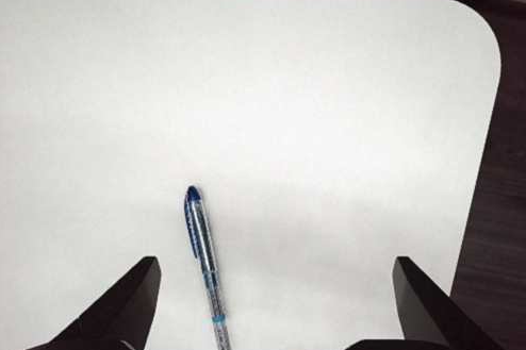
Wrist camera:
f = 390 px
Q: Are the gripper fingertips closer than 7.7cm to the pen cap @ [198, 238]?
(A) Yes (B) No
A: B
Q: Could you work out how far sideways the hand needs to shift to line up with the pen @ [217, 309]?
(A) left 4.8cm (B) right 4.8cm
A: A
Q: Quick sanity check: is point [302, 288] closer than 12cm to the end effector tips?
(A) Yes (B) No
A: B
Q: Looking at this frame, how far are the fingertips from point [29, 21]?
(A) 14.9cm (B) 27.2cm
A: B
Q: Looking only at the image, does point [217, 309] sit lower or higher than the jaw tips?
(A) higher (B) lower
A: B
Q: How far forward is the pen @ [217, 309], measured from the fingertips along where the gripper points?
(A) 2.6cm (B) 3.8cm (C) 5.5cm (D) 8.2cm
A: D
